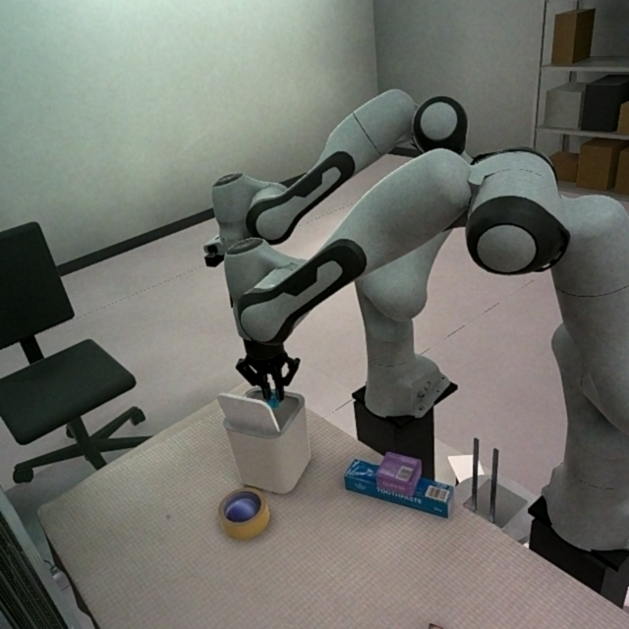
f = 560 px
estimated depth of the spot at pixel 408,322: 125 cm
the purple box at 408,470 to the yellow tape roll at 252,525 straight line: 32 cm
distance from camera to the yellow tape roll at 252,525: 107 cm
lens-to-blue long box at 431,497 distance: 106 cm
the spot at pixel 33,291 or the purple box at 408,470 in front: The purple box at 408,470
